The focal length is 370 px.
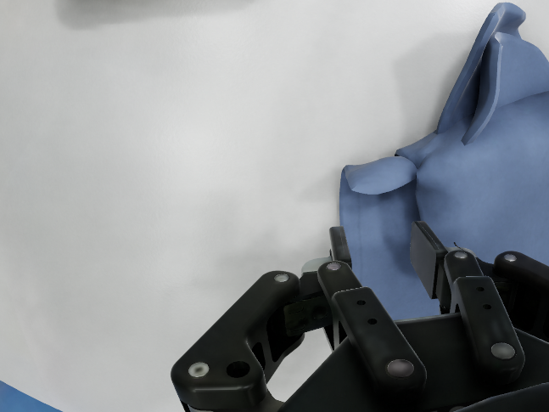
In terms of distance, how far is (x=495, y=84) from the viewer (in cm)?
14.4

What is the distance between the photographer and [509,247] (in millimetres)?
185

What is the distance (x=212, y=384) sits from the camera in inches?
3.10

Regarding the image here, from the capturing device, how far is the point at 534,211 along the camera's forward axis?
0.572 ft

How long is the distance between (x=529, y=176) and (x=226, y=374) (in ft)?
0.581

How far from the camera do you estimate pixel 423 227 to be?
0.506ft

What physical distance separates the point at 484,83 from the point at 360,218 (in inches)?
4.46

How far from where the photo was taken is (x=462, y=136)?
0.171 m

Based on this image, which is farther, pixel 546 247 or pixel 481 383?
pixel 546 247

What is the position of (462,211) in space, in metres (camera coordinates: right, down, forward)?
(0.099, 0.003, 0.176)

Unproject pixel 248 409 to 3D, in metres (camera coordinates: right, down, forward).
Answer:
(-0.008, 0.049, 0.080)

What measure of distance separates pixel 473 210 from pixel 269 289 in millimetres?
125

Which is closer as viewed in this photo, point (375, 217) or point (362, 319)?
point (362, 319)

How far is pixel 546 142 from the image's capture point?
154mm

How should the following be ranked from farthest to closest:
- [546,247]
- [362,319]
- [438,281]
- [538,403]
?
[546,247] → [438,281] → [362,319] → [538,403]

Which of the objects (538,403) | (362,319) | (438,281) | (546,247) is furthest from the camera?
(546,247)

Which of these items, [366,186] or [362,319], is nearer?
[362,319]

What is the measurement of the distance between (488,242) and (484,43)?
0.111 meters

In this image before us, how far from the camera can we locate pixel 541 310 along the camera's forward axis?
97 mm

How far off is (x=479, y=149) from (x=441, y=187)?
0.094 ft

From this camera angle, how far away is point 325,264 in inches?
5.04

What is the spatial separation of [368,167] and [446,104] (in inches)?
2.22

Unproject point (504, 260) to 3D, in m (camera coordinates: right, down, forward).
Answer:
(0.082, 0.020, 0.112)
